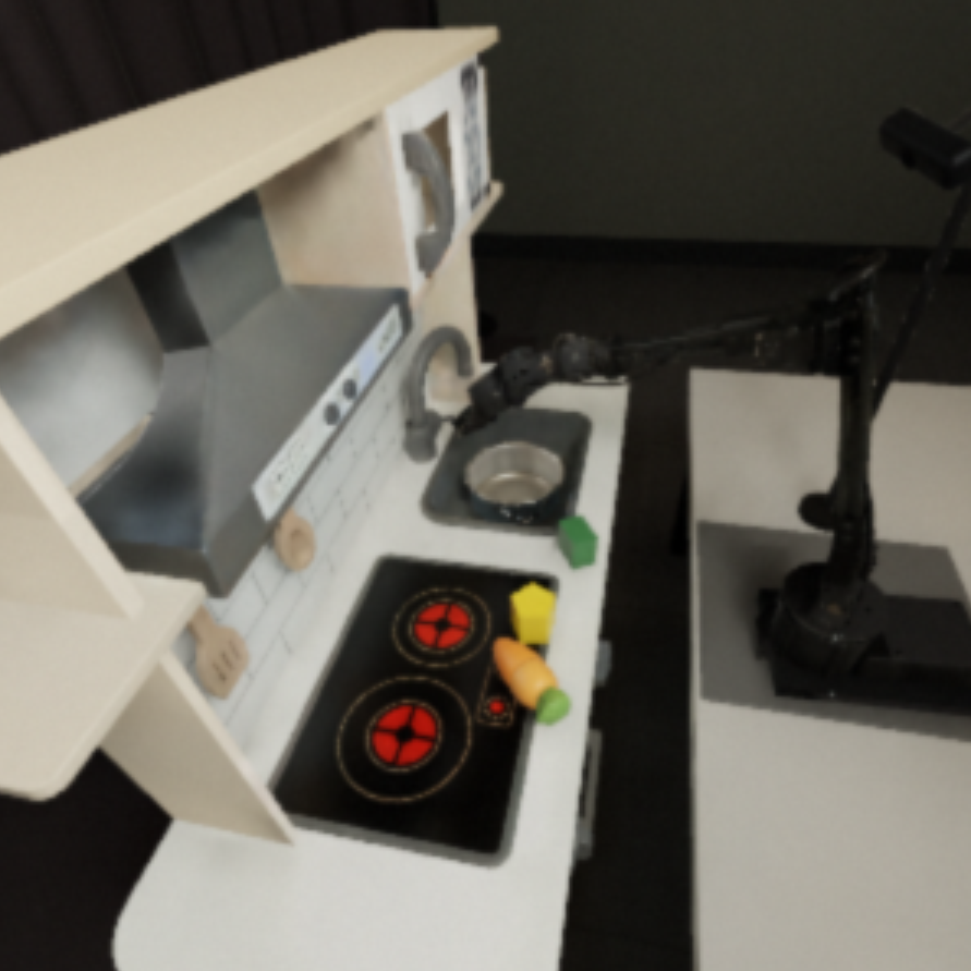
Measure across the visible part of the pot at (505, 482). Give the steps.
Real size ≈ 11.9 cm
Opposite edges: (468, 483), (559, 483)
Size in the image = 559 - 468 = 91 px
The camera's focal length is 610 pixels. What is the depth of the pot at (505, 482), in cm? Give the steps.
Depth = focal length * real size / size in the image = 610 * 11.9 / 91 = 79.8 cm
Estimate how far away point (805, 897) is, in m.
0.51
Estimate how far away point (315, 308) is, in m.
0.36
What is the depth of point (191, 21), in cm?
127.6
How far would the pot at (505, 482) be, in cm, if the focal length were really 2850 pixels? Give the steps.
Depth = focal length * real size / size in the image = 2850 * 11.9 / 91 = 372.7 cm
